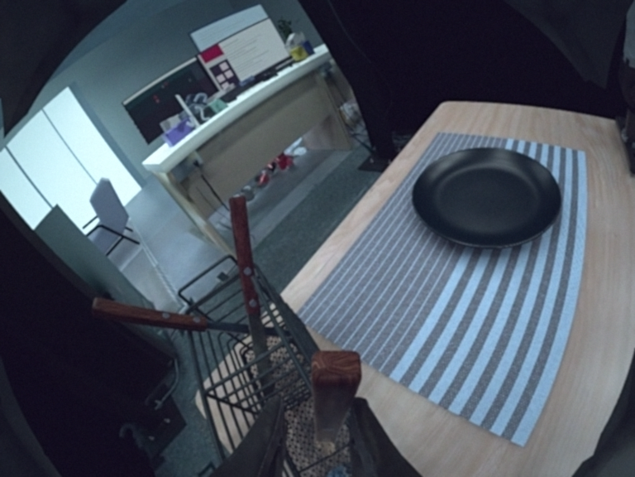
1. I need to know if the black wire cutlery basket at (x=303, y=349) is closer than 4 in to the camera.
no
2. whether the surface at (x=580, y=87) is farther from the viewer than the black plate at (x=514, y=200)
yes
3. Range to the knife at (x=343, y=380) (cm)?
about 7.0 cm
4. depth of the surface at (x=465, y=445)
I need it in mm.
about 171 mm
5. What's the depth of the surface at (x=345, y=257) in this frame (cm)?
about 38.5 cm
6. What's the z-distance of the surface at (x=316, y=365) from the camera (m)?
about 0.073 m
